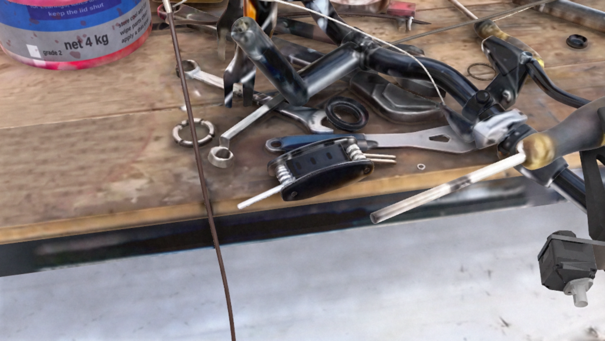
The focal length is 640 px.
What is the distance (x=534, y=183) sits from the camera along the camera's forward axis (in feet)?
2.072

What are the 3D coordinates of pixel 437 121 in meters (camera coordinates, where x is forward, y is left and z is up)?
(0.649, -0.137, 0.050)

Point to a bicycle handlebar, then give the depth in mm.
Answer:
[479,112], 592 mm

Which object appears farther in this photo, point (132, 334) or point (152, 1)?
point (132, 334)

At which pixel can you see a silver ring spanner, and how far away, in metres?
(268, 106), 0.649 metres

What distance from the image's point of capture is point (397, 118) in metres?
0.644

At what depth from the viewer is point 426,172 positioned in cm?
59.4

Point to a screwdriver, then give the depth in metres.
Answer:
(564, 140), 0.449 metres

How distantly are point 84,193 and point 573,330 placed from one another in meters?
0.697

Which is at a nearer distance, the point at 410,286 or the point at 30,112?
the point at 30,112

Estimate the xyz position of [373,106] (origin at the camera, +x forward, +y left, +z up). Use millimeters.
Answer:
(668, -74, 66)

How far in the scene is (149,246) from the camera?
0.599m

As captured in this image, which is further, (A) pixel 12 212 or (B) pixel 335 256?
(B) pixel 335 256

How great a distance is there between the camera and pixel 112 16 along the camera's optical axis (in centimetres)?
69.6

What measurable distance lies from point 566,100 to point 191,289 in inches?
23.99

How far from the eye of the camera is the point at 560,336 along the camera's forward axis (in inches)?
35.26

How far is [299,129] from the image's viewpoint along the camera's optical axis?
2.101ft

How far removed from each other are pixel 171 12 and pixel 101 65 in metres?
0.273

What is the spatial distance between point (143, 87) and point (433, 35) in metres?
0.348

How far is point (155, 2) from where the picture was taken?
83.5 cm

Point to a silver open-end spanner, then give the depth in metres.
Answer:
(311, 118), 0.641 metres
